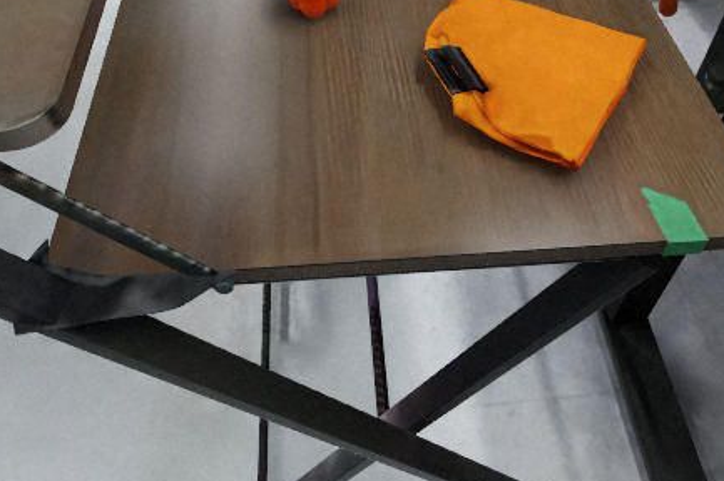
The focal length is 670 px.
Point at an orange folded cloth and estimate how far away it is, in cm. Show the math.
Position in the image: (569, 92)
Edge pixels: (426, 36), (615, 107)
Apparent size = sqrt((615 - 426)**2 + (107 - 36)**2) = 202 px
Real size ~ 14.2 cm
Distance = focal length * real size / apparent size = 670 * 14.2 / 202 = 47.1 cm
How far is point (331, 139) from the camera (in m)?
0.468
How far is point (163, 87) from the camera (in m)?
0.513
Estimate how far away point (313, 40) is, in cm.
54.2
